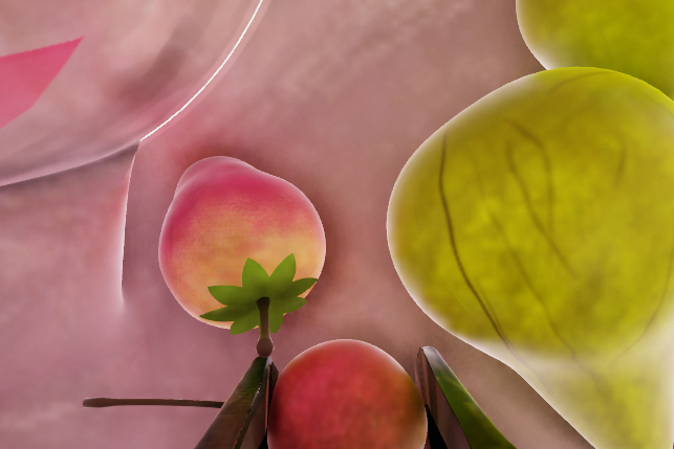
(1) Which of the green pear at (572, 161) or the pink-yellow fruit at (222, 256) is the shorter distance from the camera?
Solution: the green pear
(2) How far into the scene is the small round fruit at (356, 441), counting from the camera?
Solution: 3.0 inches
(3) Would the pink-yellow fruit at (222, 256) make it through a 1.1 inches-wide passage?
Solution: no
